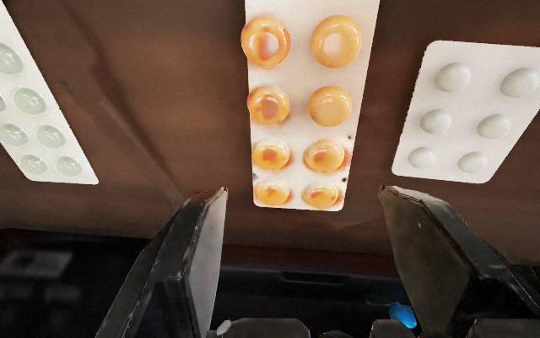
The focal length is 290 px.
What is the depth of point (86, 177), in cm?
16.0
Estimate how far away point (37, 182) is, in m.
0.170
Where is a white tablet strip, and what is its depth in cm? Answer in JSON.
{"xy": [463, 100], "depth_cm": 11.1}
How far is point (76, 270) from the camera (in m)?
0.177
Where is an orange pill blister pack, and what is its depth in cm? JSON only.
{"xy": [284, 79], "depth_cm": 11.2}
